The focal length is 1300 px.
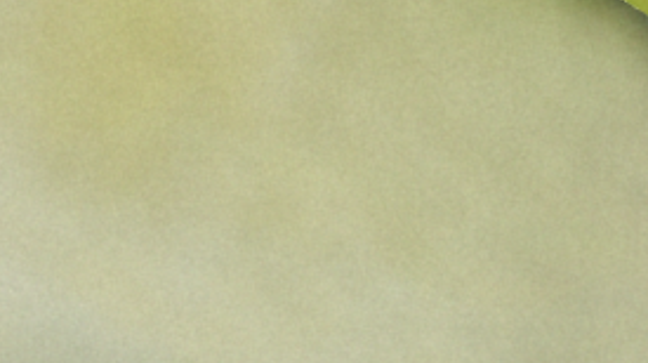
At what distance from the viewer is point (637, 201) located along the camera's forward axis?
183mm

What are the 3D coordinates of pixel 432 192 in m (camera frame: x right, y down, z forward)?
(0.016, 0.002, 0.186)

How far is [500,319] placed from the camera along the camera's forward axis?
0.599 ft

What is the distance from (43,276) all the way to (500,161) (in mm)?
67

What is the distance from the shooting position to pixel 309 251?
0.19 meters

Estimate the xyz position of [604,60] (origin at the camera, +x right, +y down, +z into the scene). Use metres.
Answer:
(0.041, -0.018, 0.186)

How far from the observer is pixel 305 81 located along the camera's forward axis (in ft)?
0.62

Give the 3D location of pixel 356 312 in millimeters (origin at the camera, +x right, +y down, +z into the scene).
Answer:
(5, 18, 185)

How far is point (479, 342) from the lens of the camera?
0.599 feet

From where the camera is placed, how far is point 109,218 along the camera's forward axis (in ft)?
0.63

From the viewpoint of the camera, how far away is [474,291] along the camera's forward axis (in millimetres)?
184

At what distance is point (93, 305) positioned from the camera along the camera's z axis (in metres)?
0.19

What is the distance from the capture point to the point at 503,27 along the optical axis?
18.8 centimetres
